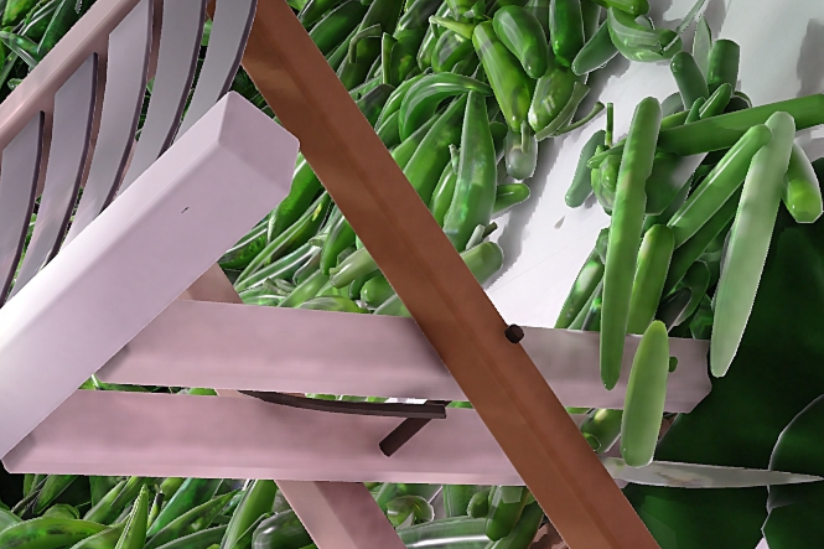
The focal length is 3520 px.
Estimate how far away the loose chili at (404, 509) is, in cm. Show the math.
Physical size ≈ 2.4 cm
Endpoints: (388, 513), (431, 505)
Size in pixels = √((431 − 388)² + (513 − 505)²) = 44 px
Distance from the camera = focal length × physical size ÷ size in pixels = 3520 × 2.4 ÷ 44 = 192.0 cm
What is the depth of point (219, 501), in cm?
211.2
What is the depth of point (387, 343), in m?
1.441
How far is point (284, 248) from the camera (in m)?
2.353
